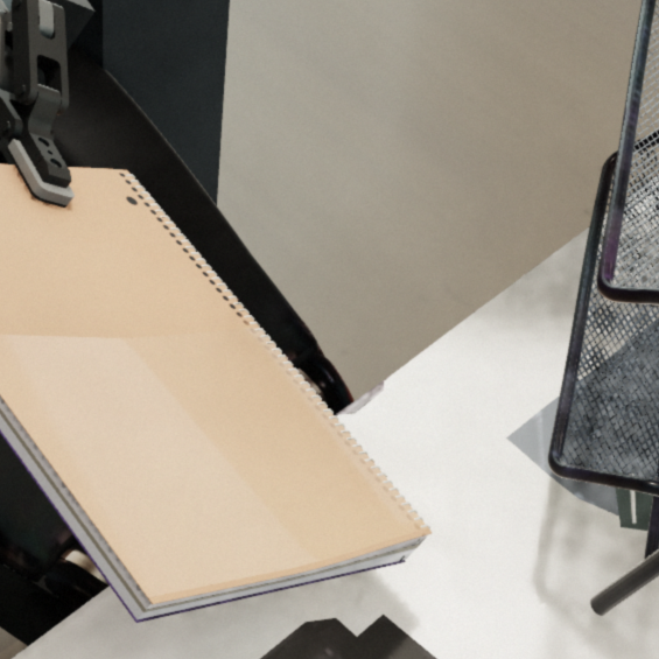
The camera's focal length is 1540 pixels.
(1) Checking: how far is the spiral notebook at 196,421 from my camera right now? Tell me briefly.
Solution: Roughly 66.3 centimeters from the viewpoint.
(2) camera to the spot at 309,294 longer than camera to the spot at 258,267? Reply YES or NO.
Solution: YES
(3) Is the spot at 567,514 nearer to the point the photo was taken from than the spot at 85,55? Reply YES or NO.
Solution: YES
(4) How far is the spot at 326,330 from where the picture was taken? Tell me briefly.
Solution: Maybe 184.1 centimeters.
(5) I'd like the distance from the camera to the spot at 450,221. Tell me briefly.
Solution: 198.6 centimeters or so.
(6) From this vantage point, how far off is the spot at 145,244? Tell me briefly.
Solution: Roughly 75.4 centimeters from the viewpoint.
